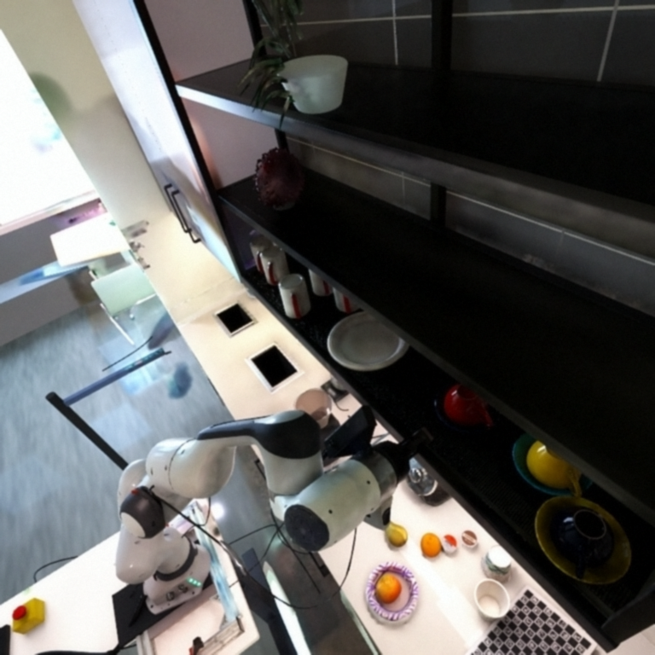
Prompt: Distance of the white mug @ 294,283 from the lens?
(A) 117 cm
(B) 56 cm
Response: A

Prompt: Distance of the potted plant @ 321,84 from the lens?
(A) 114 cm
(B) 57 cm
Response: B

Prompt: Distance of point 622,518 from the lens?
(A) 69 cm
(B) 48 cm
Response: A

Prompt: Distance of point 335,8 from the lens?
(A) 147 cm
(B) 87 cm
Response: B

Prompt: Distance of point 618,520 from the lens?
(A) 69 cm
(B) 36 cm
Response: A

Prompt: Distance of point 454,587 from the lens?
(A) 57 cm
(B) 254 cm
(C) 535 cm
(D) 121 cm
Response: D

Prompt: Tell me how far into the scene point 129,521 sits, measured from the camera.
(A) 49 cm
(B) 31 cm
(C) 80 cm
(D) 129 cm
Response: C

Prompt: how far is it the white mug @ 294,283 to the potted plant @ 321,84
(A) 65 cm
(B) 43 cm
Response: A

